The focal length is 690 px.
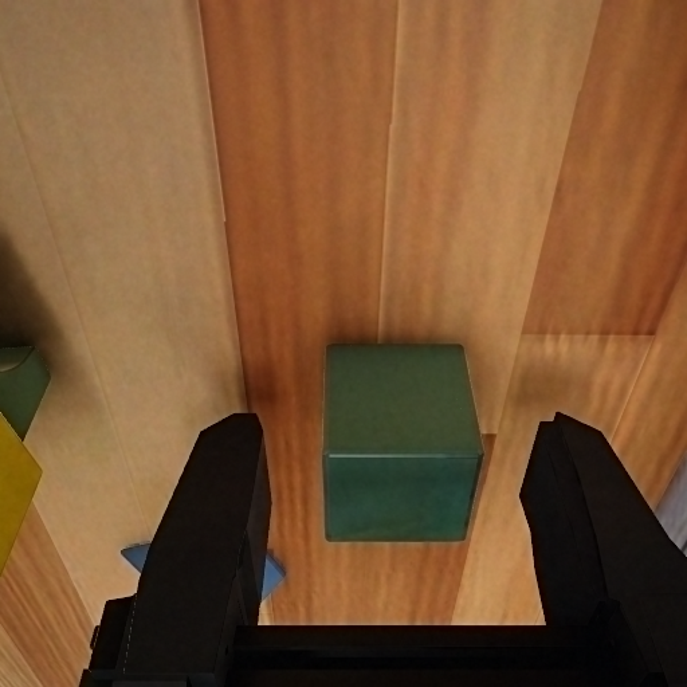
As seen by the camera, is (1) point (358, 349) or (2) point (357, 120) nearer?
(2) point (357, 120)

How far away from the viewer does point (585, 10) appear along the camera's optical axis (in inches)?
4.00

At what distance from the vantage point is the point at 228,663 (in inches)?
4.02

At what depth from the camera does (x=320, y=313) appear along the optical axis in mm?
140

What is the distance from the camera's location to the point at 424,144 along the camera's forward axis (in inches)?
4.55

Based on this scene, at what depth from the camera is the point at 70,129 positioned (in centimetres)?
11.4

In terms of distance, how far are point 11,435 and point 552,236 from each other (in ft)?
0.336

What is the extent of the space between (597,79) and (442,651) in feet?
0.302

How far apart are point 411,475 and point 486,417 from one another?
0.135ft

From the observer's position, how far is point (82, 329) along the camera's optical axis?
14.3 cm

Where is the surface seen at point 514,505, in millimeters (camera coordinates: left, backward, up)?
(-46, -184, -43)

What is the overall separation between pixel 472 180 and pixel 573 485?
55 mm

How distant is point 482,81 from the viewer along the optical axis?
109mm

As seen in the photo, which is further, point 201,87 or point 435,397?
point 435,397

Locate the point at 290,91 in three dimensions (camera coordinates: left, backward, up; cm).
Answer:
(0.8, -11.0, 4.0)

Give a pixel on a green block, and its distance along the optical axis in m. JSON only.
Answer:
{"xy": [420, 466], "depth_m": 0.125}

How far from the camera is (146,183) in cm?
12.0

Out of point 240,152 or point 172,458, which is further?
point 172,458
